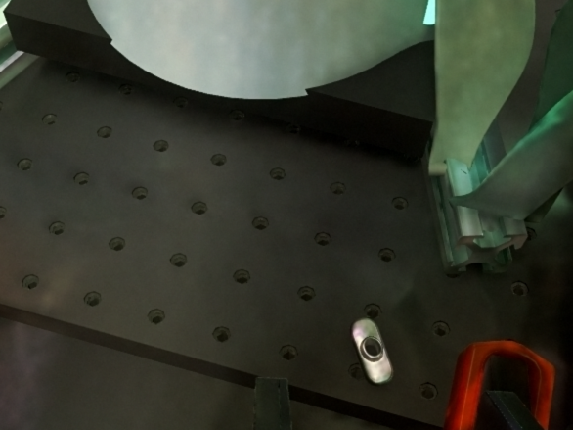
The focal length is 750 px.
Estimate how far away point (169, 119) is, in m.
0.32
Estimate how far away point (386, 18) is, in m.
0.26
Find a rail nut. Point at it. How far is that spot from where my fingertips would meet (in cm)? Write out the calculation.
Where the fingertips would meet: at (376, 423), depth ≈ 17.1 cm
Rail nut: at (362, 327), depth ≈ 27.1 cm
Forward = object depth - fingertip depth = 27.1 - 17.1 = 10.0 cm
Right of the fingertips ≈ 1.2 cm
Down from the fingertips ≈ -2.1 cm
Straight-line distance = √(forward² + right² + down²) = √(10.0² + 1.2² + (-2.1)²) = 10.3 cm
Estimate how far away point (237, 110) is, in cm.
32.4
